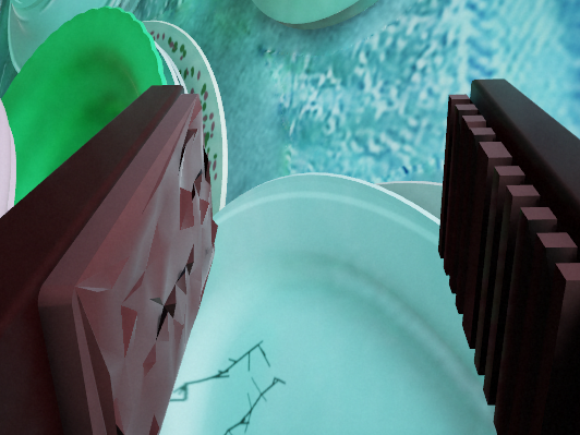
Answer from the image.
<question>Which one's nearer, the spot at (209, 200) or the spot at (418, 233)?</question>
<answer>the spot at (209, 200)</answer>
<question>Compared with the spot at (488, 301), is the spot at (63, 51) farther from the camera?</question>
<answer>yes</answer>
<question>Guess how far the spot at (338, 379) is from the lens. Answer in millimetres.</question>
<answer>217 mm</answer>
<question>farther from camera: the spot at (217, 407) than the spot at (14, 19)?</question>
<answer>no</answer>
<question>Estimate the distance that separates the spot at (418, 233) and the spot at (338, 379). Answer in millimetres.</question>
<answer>62 mm</answer>
